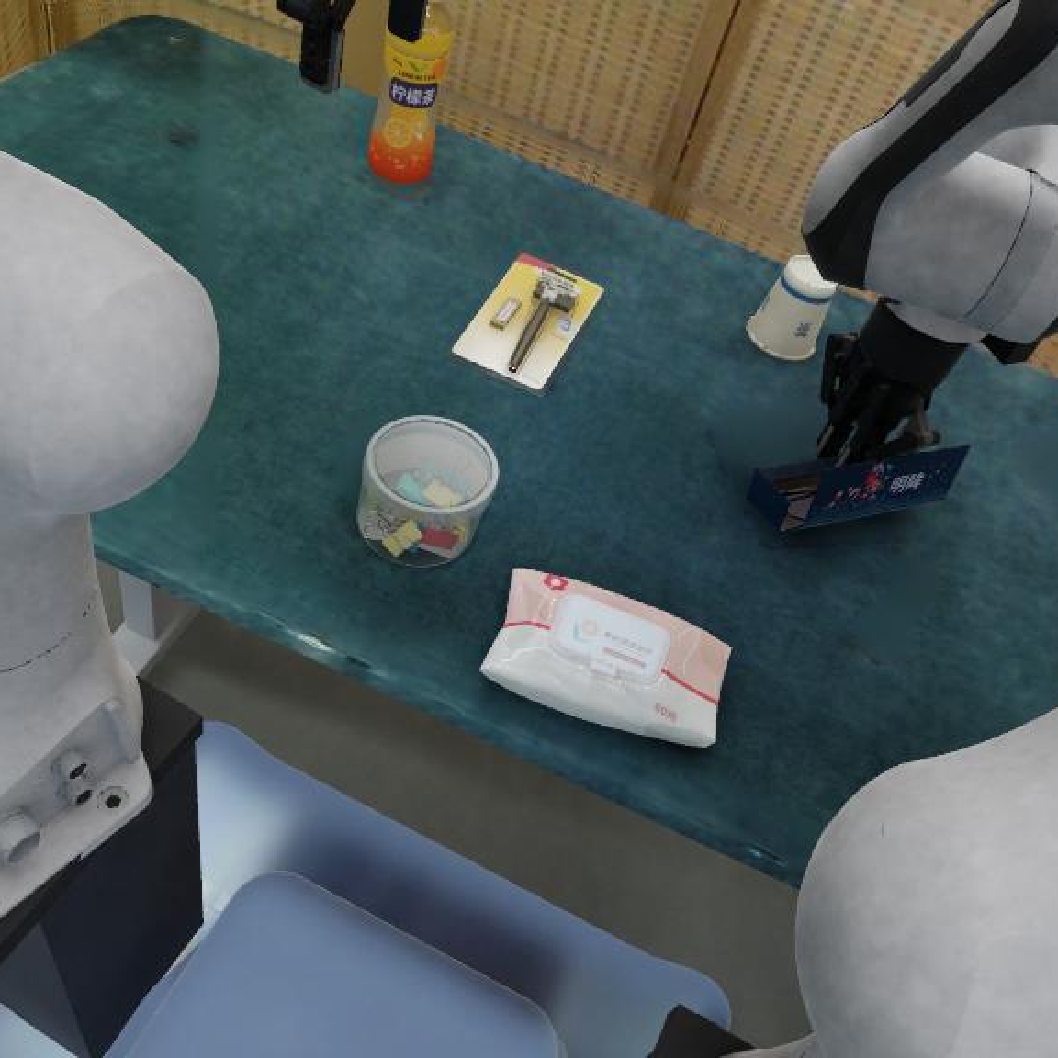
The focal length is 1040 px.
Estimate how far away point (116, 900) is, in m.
0.71
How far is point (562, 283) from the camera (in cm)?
103.3
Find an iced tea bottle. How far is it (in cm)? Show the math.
Location: (412, 160)
Edges: (382, 87), (438, 95)
Span in pixels = √((438 − 382)² + (95 − 87)²) = 57 px
Actual span ≈ 5.7 cm
Distance from the camera = focal length × actual span / span in pixels = 1040 × 5.7 / 57 = 104.0 cm
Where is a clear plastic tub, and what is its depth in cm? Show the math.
Location: (423, 548)
Edges: (356, 514), (468, 545)
Span in pixels = √((468 − 356)² + (545 − 514)²) = 116 px
Actual span ≈ 8.7 cm
Distance from the camera = focal length × actual span / span in pixels = 1040 × 8.7 / 116 = 78.0 cm
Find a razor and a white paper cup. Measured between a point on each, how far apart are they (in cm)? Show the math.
Razor: pixel (518, 337), depth ≈ 94.6 cm
White paper cup: pixel (796, 289), depth ≈ 99.9 cm
Gap across the image ≈ 27.2 cm
Depth gap = 99.9 − 94.6 = 5.3 cm
Straight-line distance = √(gap across the image² + depth gap²) = √(27.2² + 5.3²) = 27.7 cm
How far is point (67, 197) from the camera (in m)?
0.34
